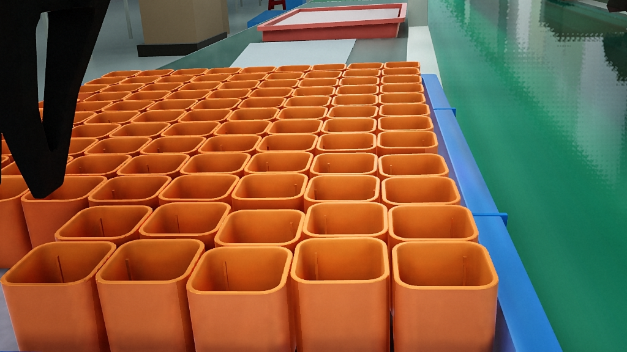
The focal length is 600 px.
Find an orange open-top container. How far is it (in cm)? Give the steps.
Pixel: (401, 121)
Endpoints: (377, 125), (432, 123)
Size in the image = √((432 - 377)² + (125 - 123)²) = 55 px
True size ≈ 3.2 cm
Depth = focal length · true size / size in the image = 600 · 3.2 / 55 = 34.9 cm
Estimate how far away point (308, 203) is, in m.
0.250
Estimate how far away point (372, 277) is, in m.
0.217
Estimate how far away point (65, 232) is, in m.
0.235
